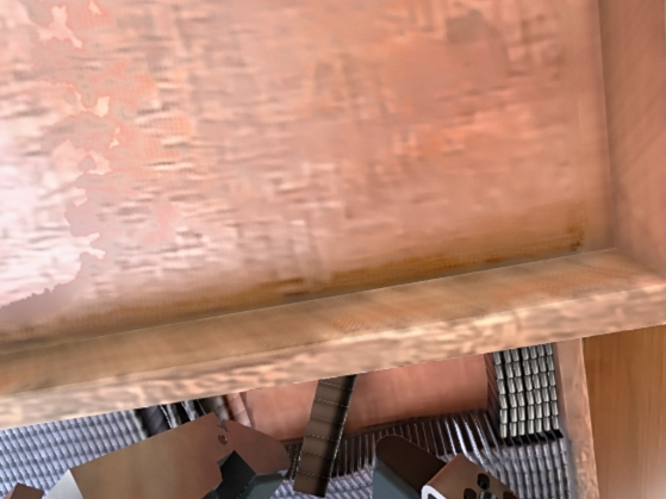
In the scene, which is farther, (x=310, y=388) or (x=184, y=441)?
(x=310, y=388)

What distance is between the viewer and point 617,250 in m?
0.100

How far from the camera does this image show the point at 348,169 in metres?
0.097

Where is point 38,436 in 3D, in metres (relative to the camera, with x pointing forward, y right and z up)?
(0.203, -0.142, -0.085)

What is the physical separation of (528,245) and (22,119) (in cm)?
14.7

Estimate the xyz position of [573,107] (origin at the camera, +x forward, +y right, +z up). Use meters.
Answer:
(0.086, 0.062, 0.037)

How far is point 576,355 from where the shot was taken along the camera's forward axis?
0.164 m

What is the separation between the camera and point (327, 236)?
0.106 meters

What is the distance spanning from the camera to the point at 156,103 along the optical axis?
0.305 ft

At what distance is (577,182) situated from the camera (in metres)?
0.094

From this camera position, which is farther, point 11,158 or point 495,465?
point 495,465

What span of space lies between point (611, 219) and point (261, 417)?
18.7 centimetres

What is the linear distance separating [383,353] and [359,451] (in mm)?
134

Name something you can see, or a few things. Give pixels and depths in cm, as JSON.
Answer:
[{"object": "brown ribbed strip", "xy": [328, 422], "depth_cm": 19.5}]

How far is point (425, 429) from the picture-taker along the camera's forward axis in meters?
0.205

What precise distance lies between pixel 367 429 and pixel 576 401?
100mm

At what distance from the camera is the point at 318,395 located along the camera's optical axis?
0.193 m

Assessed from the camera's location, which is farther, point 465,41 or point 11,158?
point 11,158
